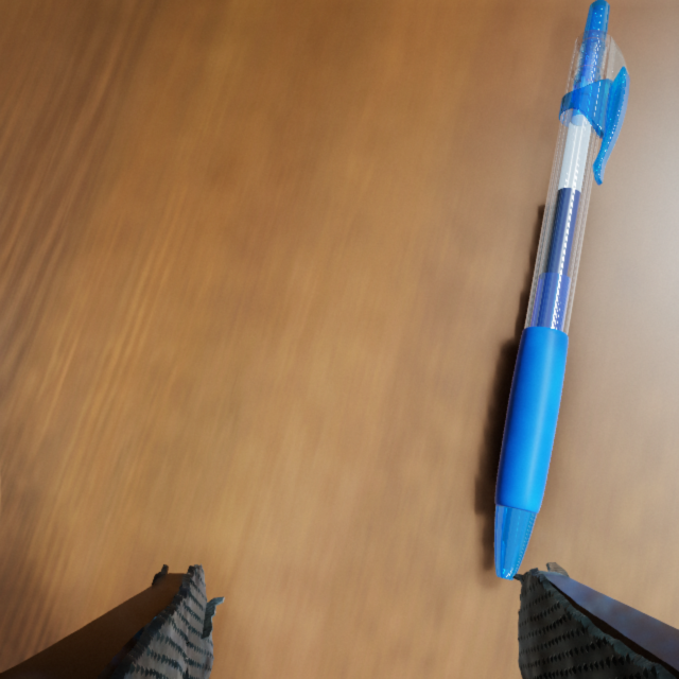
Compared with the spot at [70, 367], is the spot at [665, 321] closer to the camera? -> yes
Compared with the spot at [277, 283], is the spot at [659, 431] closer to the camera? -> yes
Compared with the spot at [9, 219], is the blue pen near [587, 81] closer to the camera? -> yes
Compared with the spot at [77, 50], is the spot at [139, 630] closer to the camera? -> yes
